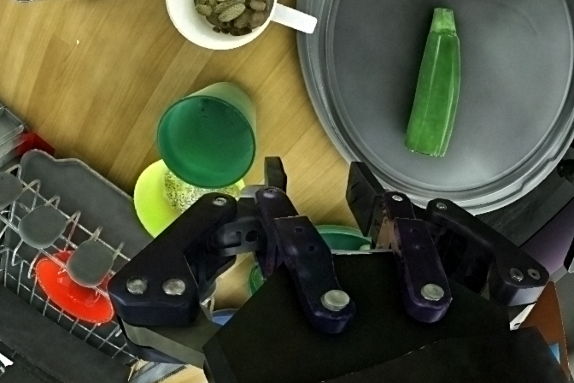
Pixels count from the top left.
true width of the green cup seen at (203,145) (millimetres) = 76
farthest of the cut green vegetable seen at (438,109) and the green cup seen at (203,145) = green cup
